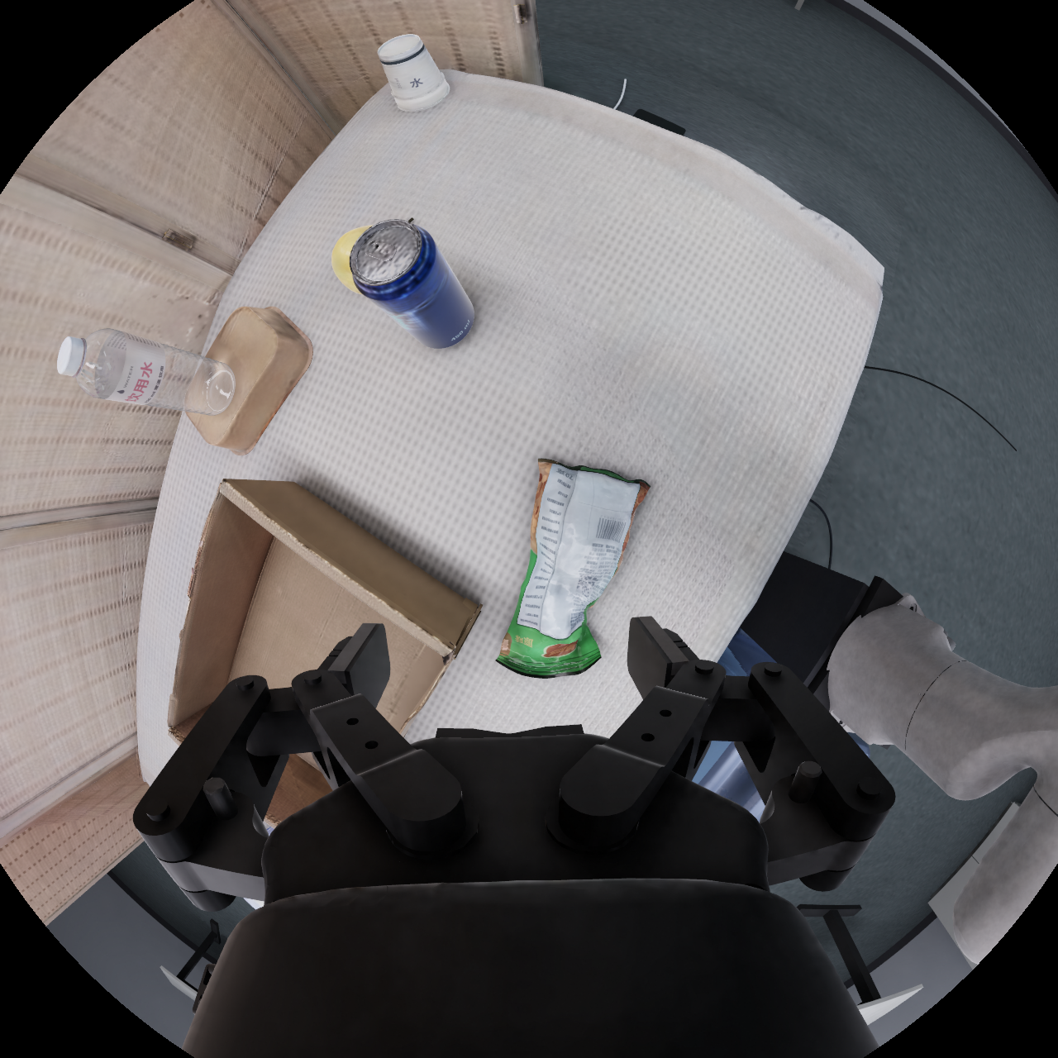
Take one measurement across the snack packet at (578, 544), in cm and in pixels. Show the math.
Actual size: about 20.1 cm
Opposite edges: (550, 678), (595, 468)
Size in pixels = sqrt((595 - 550)^2 + (678 - 468)^2) = 215 px
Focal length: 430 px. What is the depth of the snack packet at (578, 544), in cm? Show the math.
Depth = focal length * actual size / size in pixels = 430 * 20.1 / 215 = 40.2 cm
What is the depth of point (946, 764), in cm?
19.1
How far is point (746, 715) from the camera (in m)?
0.094
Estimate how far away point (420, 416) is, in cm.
40.8
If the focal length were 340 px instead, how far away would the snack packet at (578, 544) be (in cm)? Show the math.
Depth = focal length * actual size / size in pixels = 340 * 20.1 / 215 = 31.8 cm
